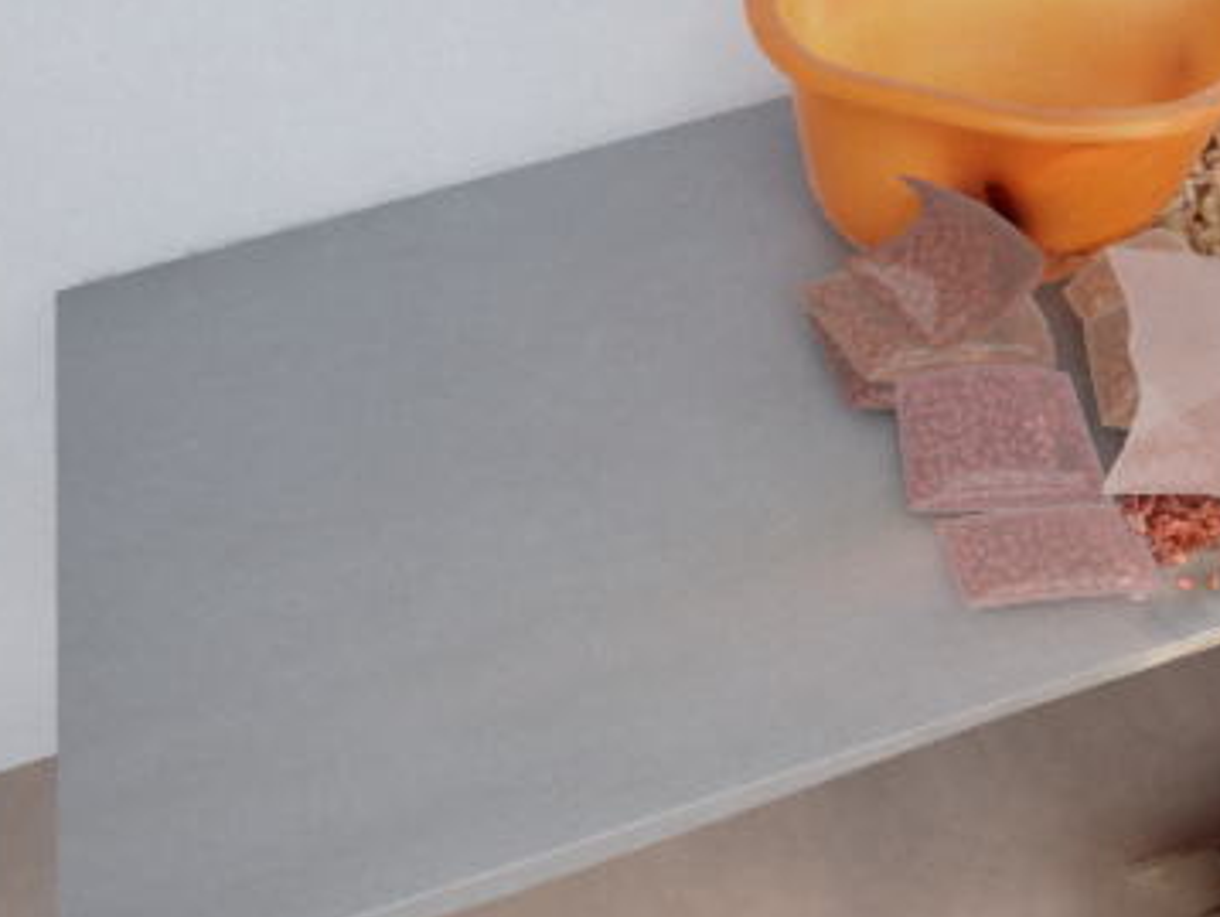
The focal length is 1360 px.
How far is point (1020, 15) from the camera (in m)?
1.425
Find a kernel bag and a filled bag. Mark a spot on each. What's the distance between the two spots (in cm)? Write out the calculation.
Kernel bag: at (1047, 461), depth ≈ 109.1 cm
Filled bag: at (989, 274), depth ≈ 111.8 cm
Gap in the image plane ≈ 16.1 cm
Depth gap = 111.8 - 109.1 = 2.7 cm
Distance = sqrt(gap in the image plane^2 + depth gap^2) = sqrt(16.1^2 + 2.7^2) = 16.3 cm
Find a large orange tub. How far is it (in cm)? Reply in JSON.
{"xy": [1088, 97], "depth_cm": 141.7}
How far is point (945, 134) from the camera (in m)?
1.101
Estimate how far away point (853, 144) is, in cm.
116.8
